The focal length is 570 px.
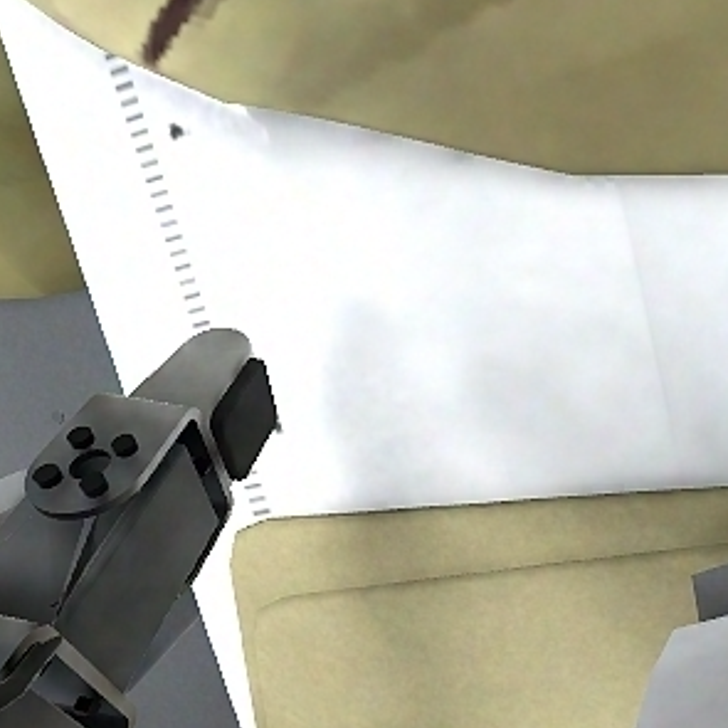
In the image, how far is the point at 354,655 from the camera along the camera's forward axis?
203 millimetres

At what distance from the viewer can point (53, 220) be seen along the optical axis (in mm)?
544

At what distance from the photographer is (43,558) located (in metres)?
0.099

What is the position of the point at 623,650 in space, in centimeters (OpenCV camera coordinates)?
(8.9, 9.5, 17.6)

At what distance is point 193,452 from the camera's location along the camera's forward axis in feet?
0.415

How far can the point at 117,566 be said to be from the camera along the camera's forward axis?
3.98 inches

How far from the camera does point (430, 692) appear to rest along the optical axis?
19.7cm

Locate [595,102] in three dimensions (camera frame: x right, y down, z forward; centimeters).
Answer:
(6.7, -7.3, 14.7)

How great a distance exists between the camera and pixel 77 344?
0.605 metres

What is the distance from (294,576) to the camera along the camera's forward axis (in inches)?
8.23

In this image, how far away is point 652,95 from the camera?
0.467 feet
